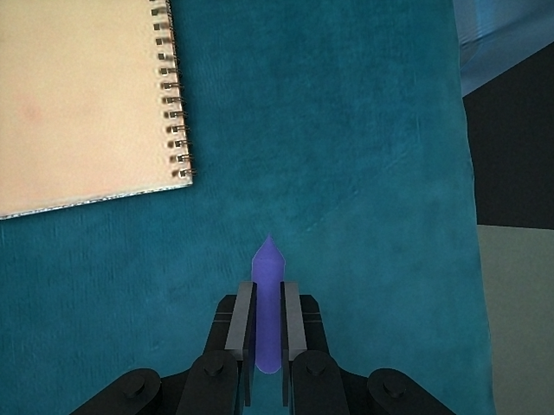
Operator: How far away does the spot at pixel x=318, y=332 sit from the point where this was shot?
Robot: 9.7 cm
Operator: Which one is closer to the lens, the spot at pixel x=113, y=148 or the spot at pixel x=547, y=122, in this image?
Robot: the spot at pixel x=113, y=148
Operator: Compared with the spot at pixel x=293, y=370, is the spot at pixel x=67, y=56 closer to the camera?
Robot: no
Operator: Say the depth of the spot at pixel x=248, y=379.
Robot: 8.9 cm
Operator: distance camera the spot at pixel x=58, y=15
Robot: 17.2 cm
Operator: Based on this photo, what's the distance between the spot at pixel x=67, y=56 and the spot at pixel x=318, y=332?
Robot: 19.6 cm
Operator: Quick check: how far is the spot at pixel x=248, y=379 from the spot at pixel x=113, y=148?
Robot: 14.7 cm
